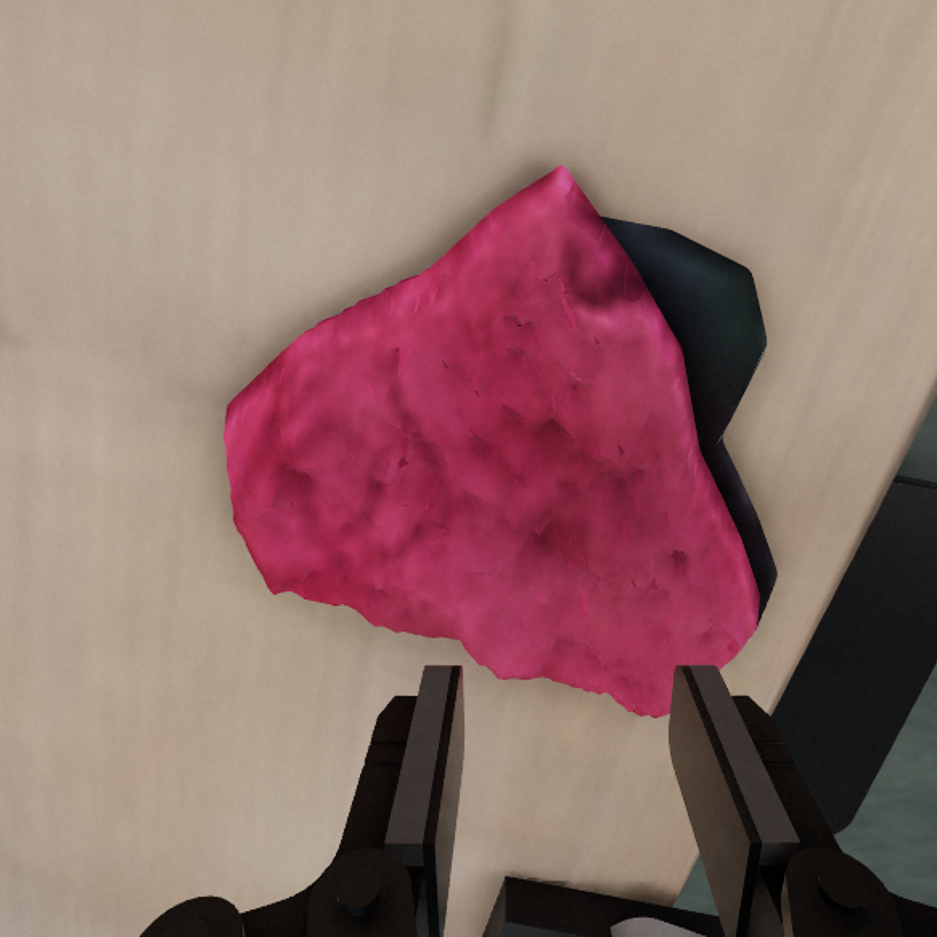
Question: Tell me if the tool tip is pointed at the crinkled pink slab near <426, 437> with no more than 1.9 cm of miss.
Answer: No.

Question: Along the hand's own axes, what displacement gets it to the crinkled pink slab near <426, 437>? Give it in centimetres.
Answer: left 3.5; up 2.9; forward 7.4

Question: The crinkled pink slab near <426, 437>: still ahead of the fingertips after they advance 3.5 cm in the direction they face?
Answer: Yes.

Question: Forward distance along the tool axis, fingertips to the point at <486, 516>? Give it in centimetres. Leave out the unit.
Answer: 7.5

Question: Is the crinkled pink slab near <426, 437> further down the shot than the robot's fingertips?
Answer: No.

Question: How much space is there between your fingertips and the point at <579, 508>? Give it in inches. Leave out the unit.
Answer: 2.9

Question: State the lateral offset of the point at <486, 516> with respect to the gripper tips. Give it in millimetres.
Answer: left 19

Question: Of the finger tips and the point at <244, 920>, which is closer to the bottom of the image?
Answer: The point at <244, 920>.

